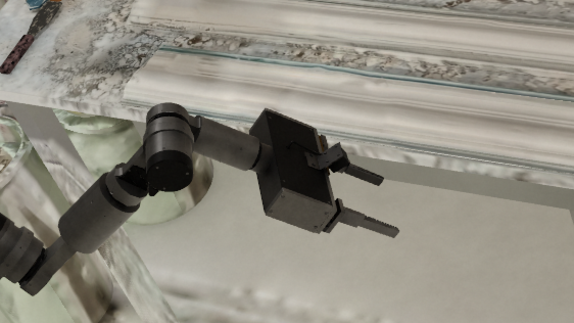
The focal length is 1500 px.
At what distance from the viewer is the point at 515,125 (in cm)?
224.8

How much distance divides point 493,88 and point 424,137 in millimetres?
136

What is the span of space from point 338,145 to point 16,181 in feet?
4.946

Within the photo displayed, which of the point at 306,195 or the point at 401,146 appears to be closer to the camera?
the point at 306,195

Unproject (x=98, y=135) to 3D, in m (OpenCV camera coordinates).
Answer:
(-0.433, -0.060, 3.460)

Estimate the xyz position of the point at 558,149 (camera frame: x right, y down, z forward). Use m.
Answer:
(0.394, -0.017, 2.184)

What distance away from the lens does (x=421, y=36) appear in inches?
96.99

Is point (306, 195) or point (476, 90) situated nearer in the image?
point (306, 195)

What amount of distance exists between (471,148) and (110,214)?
68.0cm

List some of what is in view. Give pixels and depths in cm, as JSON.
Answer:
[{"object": "grey scraper", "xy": [46, 12], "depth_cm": 291.6}, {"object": "off-white molding", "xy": [431, 37], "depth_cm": 245.3}]

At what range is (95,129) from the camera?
11.284 feet

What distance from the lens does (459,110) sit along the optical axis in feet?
7.607

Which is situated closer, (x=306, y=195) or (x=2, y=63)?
(x=306, y=195)

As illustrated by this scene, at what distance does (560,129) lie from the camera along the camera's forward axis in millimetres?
2214

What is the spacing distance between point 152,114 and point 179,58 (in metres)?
0.914

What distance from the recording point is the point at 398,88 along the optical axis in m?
2.405

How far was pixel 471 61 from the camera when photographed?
239.3cm

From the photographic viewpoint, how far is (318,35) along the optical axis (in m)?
2.569
